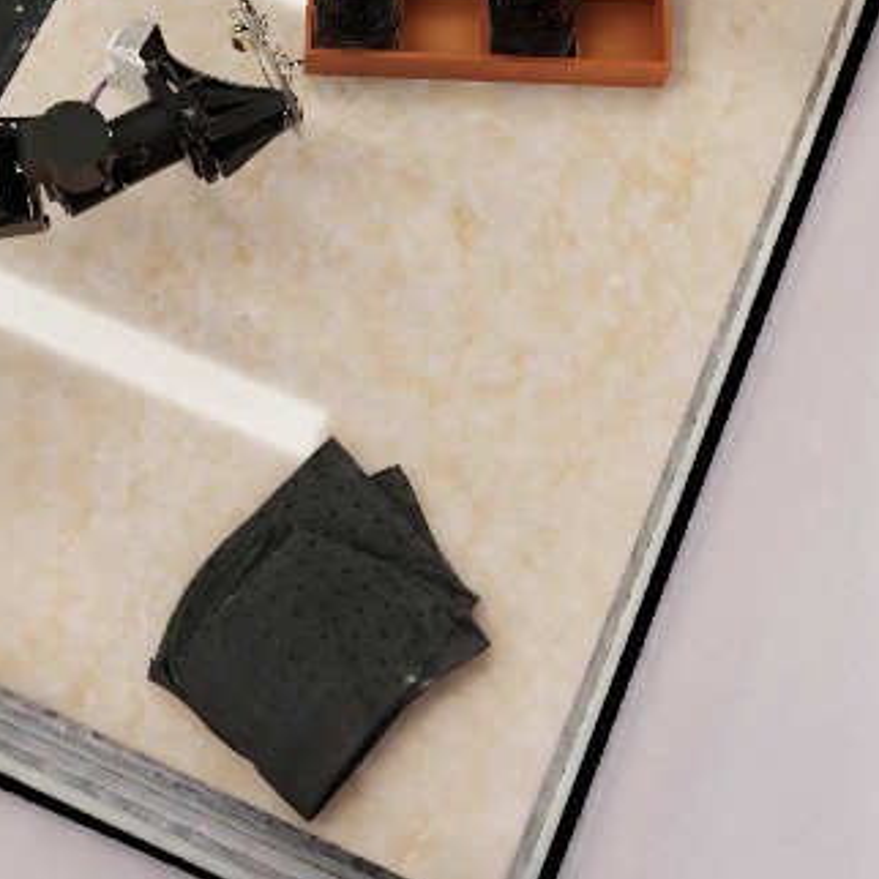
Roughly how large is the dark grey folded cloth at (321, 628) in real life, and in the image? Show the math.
Actual span ~ 25.1 cm
Edge pixels: (215, 735), (427, 524)
Span in pixels = sqrt((427 - 215)**2 + (735 - 524)**2) = 299 px
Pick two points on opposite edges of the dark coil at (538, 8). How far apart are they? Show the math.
Actual span ~ 8.6 cm
Edge pixels: (488, 8), (578, 8)
Span in pixels = 578 - 488 = 90 px
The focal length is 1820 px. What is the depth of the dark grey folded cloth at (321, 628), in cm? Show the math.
Depth = focal length * actual span / span in pixels = 1820 * 25.1 / 299 = 152.8 cm
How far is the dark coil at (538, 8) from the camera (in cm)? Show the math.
Depth = focal length * actual span / span in pixels = 1820 * 8.6 / 90 = 173.9 cm
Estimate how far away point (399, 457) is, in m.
1.62
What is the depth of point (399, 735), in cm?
153.4
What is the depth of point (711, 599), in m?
1.41
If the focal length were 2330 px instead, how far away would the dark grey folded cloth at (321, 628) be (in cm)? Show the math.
Depth = focal length * actual span / span in pixels = 2330 * 25.1 / 299 = 195.6 cm
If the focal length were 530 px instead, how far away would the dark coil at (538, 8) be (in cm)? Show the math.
Depth = focal length * actual span / span in pixels = 530 * 8.6 / 90 = 50.6 cm
